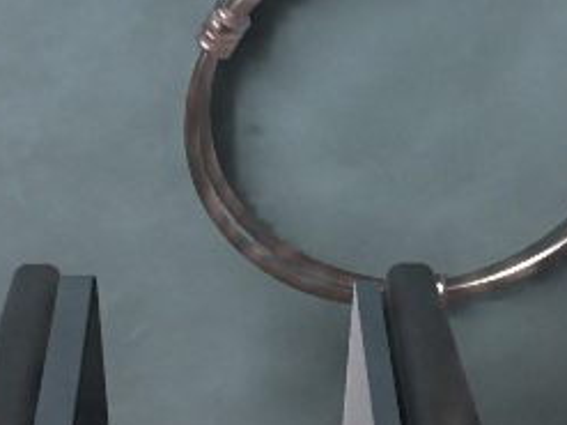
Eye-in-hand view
Seen from the camera, of the spot at pixel 386,315 and the spot at pixel 311,407 the further one is the spot at pixel 311,407.
The distance from the spot at pixel 44,269 to the spot at pixel 304,182 is 39 mm.
A string stretched from the spot at pixel 216,129 to the spot at pixel 228,308 would measure 25 mm.
The depth of the spot at pixel 304,182 is 131 mm.
Relative to the camera, the spot at pixel 216,129 sits at a depth of 127 mm.
The estimated depth of the spot at pixel 228,308 from the camera is 141 mm.
